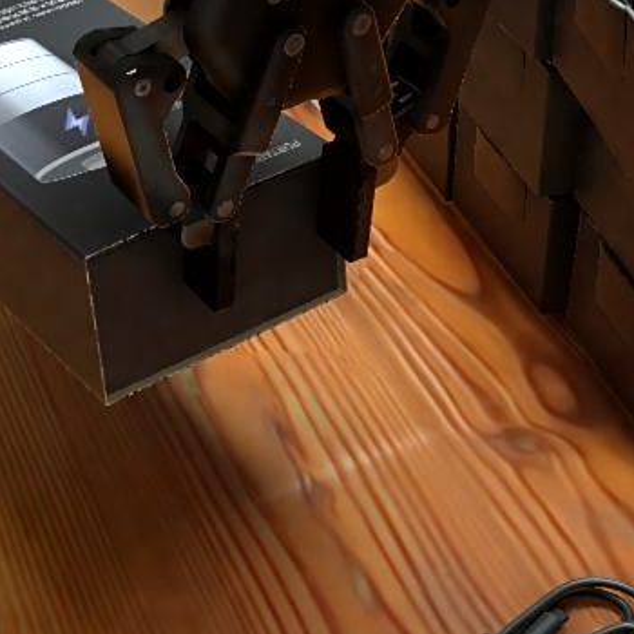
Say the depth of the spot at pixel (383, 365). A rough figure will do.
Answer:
About 0.77 m
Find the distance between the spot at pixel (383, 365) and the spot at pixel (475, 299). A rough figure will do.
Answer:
About 0.06 m
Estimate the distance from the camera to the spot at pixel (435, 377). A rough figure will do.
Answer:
About 0.76 m
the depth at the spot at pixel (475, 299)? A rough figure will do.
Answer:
About 0.81 m
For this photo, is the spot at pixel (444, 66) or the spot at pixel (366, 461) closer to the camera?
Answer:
The spot at pixel (444, 66)
